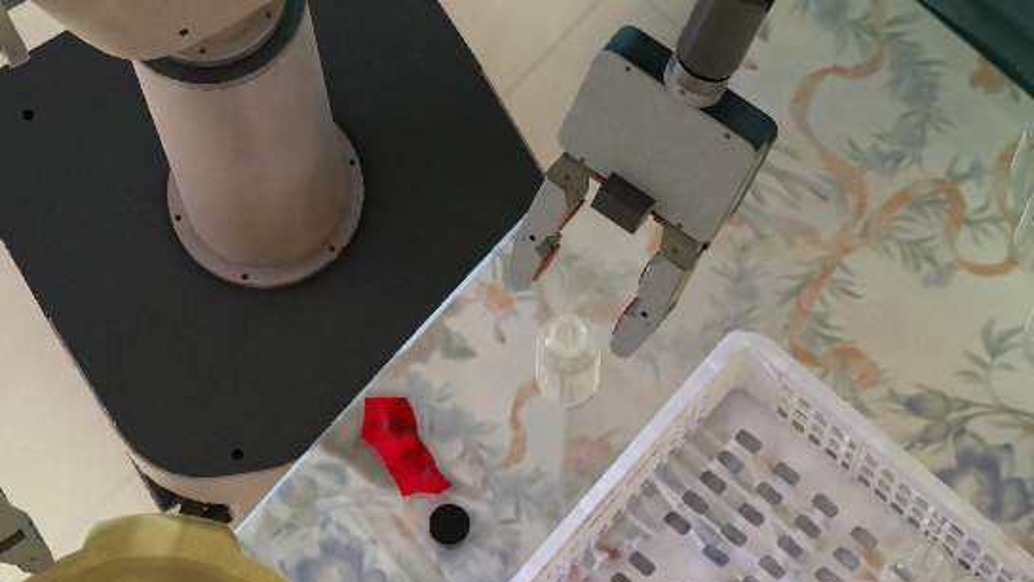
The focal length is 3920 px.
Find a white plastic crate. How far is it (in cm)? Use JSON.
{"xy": [738, 396], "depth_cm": 330.3}
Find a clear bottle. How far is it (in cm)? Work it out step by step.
Position in the image: (569, 358)
Opposite edges: (536, 360), (600, 360)
Size in the image = 600 - 536 = 64 px
True size ~ 5.2 cm
Distance = focal length * true size / size in the image = 3920 * 5.2 / 64 = 318.5 cm
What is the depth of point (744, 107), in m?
2.914
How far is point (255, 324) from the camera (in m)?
3.791
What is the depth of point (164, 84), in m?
3.244
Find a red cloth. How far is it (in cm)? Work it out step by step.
Position in the image: (394, 432)
Opposite edges: (373, 397), (422, 492)
Size in the image = sqrt((422 - 373)**2 + (492 - 397)**2) = 107 px
True size ~ 9.0 cm
Distance = focal length * true size / size in the image = 3920 * 9.0 / 107 = 329.7 cm
